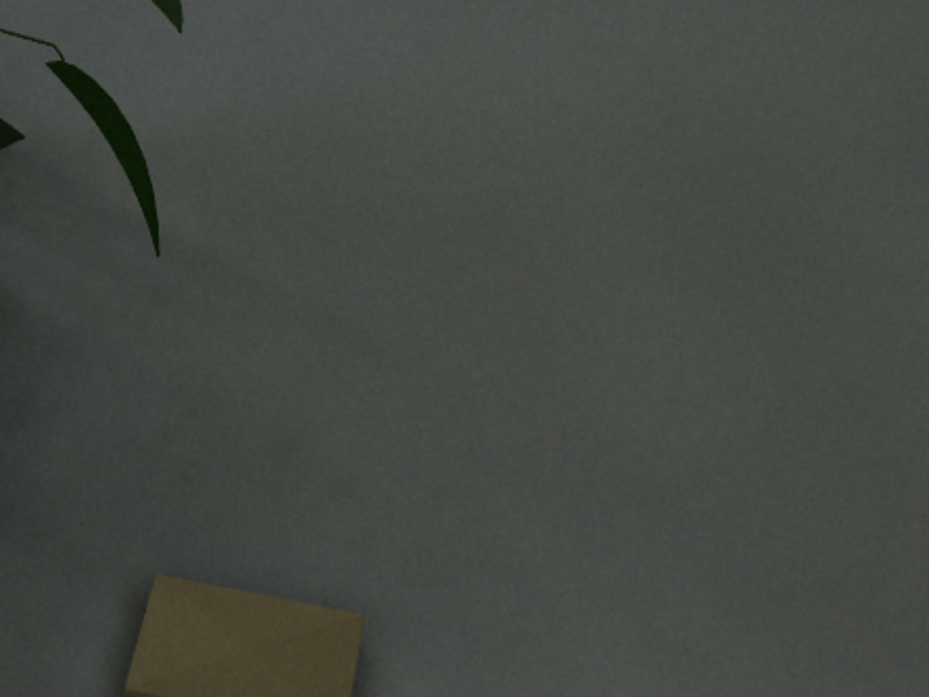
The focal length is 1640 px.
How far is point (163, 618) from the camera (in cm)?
57.1
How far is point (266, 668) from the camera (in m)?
0.57
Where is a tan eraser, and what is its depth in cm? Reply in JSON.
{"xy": [253, 637], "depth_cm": 57.3}
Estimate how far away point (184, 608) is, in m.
0.57
